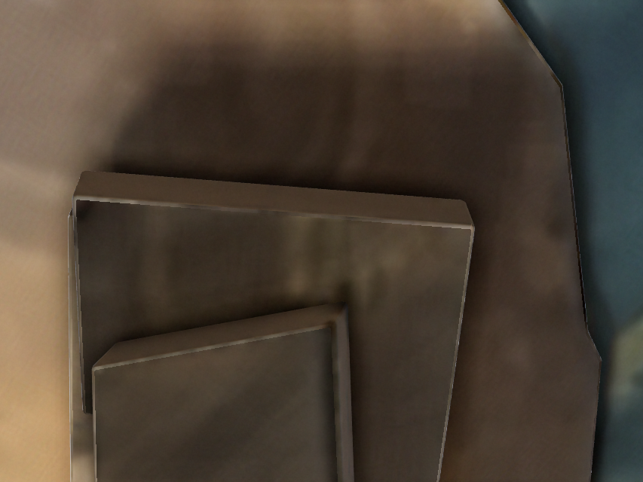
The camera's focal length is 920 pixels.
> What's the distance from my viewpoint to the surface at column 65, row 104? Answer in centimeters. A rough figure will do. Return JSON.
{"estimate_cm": 11}
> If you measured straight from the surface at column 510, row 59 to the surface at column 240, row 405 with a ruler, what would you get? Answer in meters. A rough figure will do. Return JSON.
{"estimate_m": 0.05}
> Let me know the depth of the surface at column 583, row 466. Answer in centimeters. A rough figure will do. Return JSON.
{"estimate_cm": 14}
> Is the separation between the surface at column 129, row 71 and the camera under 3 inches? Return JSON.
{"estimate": false}
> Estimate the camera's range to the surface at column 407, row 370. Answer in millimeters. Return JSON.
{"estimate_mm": 114}
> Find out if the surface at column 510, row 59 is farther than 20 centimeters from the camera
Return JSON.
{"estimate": false}
